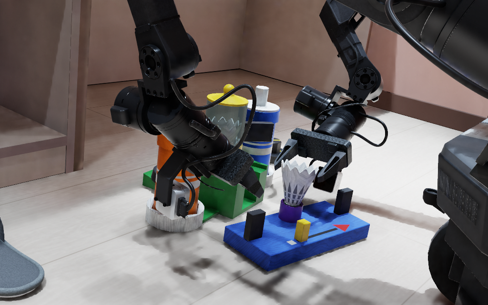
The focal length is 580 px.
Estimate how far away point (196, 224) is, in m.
0.957
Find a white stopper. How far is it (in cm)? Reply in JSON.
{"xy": [260, 101], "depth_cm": 113.3}
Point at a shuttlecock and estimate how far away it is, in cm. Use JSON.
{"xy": [302, 176], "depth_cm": 93.8}
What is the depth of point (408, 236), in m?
1.048
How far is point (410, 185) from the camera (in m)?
1.309
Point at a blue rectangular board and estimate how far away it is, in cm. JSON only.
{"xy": [271, 245], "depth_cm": 88.3}
